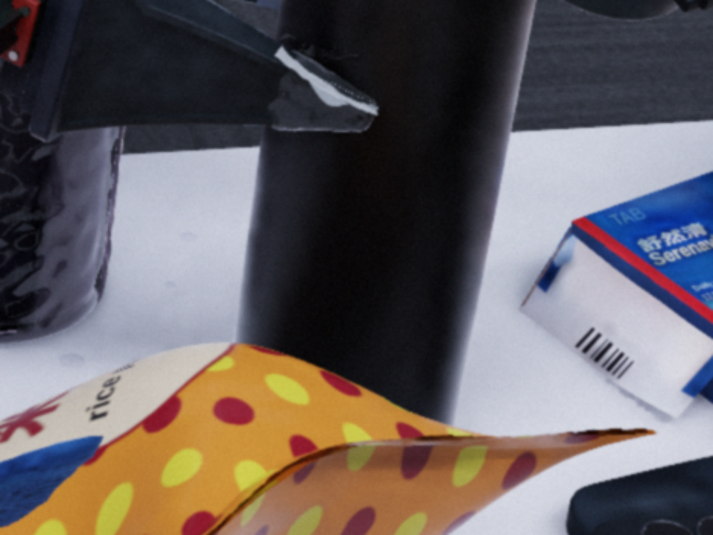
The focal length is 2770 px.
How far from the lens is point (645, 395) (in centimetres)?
83.0

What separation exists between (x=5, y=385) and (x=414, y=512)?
0.170m

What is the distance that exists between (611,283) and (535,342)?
3.0cm

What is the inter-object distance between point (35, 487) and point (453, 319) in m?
0.296

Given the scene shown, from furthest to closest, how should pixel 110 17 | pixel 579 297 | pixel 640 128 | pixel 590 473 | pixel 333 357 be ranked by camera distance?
pixel 640 128, pixel 579 297, pixel 590 473, pixel 333 357, pixel 110 17

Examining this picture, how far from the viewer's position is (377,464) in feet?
2.138

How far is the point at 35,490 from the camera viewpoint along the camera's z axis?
45.7 centimetres

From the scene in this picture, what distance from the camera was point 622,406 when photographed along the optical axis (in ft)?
2.724

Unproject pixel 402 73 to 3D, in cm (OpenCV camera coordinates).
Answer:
(1.1, -4.8, 68.8)

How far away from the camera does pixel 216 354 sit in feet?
2.137

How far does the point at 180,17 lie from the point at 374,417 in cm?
11.1

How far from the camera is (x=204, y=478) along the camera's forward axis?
0.612m

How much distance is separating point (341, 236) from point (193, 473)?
11.8cm

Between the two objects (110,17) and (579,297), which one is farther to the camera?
(579,297)

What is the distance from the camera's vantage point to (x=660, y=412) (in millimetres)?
830

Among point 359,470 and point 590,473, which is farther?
point 590,473

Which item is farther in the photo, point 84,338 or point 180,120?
point 84,338

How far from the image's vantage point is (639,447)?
2.668 feet

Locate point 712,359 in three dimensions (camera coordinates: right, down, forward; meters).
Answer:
(0.106, 0.027, 0.825)

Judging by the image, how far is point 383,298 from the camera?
0.723m

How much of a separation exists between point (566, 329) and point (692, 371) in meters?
0.048

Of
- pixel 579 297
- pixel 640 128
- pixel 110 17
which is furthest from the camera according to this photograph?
pixel 640 128

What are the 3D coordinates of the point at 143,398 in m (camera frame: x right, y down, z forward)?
(-0.049, 0.030, 0.641)
